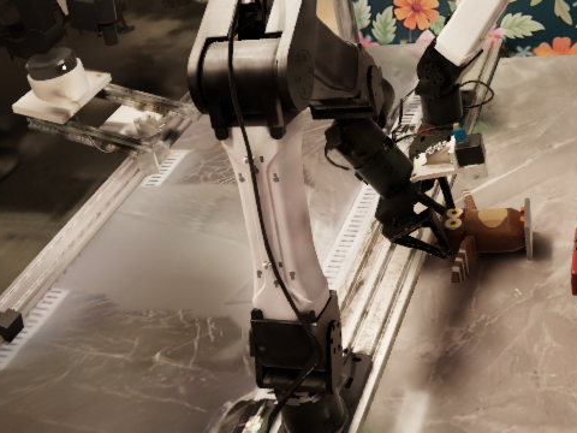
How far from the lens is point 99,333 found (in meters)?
1.065

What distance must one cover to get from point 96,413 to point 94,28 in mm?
687

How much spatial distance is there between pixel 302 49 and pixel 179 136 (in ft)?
2.681

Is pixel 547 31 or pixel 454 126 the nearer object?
pixel 454 126

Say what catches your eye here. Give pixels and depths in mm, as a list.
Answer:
- owl (511, 226): 979 mm

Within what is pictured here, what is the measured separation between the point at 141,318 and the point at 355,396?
1.114ft

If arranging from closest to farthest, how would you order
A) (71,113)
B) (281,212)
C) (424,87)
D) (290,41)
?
(290,41) < (281,212) < (424,87) < (71,113)

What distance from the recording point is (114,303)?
3.642 feet

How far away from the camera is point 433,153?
3.138 ft

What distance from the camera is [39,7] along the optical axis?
138.4 cm

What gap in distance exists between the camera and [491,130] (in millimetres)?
1253

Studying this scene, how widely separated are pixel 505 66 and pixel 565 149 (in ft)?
0.981

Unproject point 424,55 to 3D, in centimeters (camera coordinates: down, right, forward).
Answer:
(-23.5, 20.0, 118.5)

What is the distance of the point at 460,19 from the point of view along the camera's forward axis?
44.22 inches

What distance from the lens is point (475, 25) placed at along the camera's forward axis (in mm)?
1114

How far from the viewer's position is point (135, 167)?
1.389 m

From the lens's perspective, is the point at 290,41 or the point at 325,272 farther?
the point at 325,272

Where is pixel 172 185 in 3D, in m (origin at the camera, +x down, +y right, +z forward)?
(-0.050, -0.189, 1.334)
